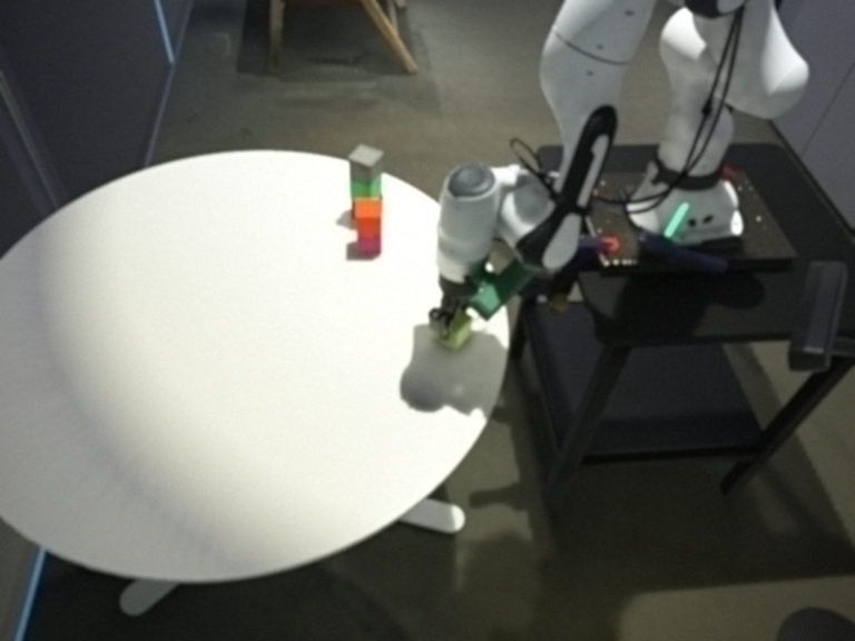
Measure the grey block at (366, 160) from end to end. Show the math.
Actual size ~ 7.2 cm
Opposite edges: (359, 182), (371, 148)
Apparent size = sqrt((371 - 359)**2 + (182 - 148)**2) = 36 px
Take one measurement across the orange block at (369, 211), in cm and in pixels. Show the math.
Actual size ~ 7.1 cm
Opposite edges: (369, 199), (369, 235)
Apparent size = 235 - 199 = 36 px
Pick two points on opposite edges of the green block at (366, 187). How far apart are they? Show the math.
Actual size ~ 7.2 cm
Opposite edges: (348, 189), (382, 186)
Apparent size = sqrt((382 - 348)**2 + (189 - 186)**2) = 34 px
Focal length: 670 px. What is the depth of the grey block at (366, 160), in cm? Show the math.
Depth = focal length * actual size / apparent size = 670 * 7.2 / 36 = 134.0 cm
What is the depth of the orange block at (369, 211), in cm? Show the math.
Depth = focal length * actual size / apparent size = 670 * 7.1 / 36 = 132.1 cm
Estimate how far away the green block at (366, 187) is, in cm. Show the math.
Depth = focal length * actual size / apparent size = 670 * 7.2 / 34 = 141.9 cm
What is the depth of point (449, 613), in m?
1.624
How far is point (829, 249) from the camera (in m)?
1.411
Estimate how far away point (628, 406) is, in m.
1.741
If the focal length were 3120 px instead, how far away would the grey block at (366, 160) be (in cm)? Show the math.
Depth = focal length * actual size / apparent size = 3120 * 7.2 / 36 = 624.0 cm
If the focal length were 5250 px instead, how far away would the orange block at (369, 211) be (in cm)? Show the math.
Depth = focal length * actual size / apparent size = 5250 * 7.1 / 36 = 1035.4 cm
